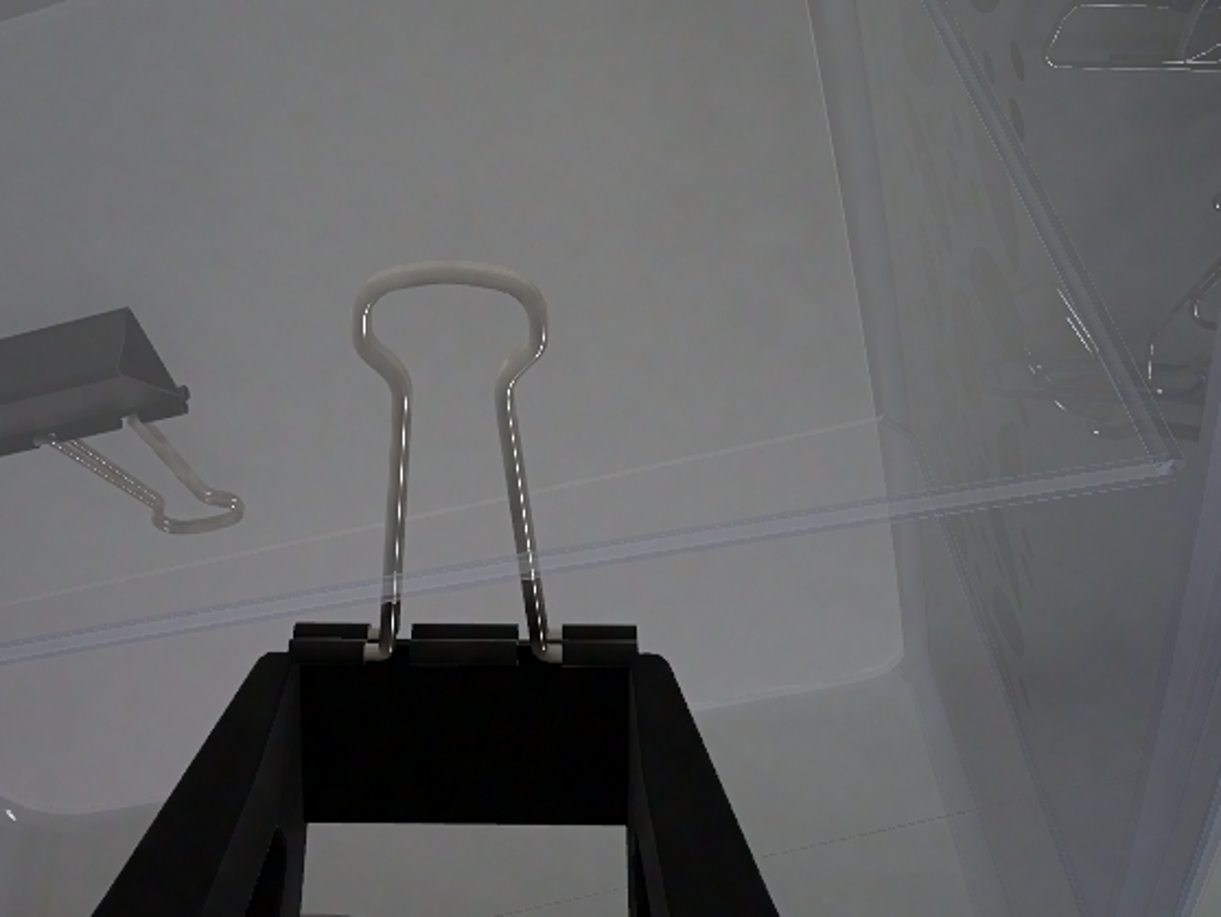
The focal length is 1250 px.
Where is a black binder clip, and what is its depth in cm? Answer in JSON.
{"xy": [508, 703], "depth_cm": 11.8}
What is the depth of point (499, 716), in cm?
11.8
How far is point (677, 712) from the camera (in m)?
0.107
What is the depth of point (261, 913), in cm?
11.0
